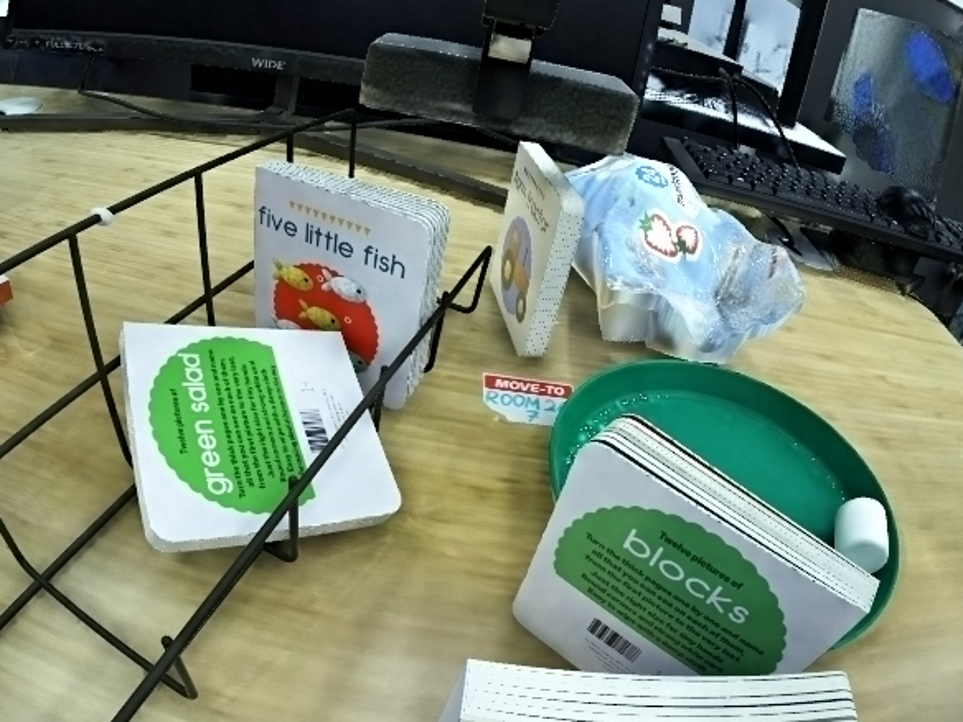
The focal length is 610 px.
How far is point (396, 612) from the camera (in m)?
0.199
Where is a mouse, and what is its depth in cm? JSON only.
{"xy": [901, 196], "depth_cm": 53.3}
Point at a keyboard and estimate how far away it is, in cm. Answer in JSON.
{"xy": [803, 200], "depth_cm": 52.2}
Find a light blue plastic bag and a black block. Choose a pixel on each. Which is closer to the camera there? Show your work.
Light blue plastic bag: pixel (746, 292), depth ≈ 37.2 cm
Black block: pixel (422, 70), depth ≈ 25.7 cm
Compare the depths: 25.7 < 37.2
Answer: black block
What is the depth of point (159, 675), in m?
0.115
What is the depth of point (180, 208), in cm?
42.8
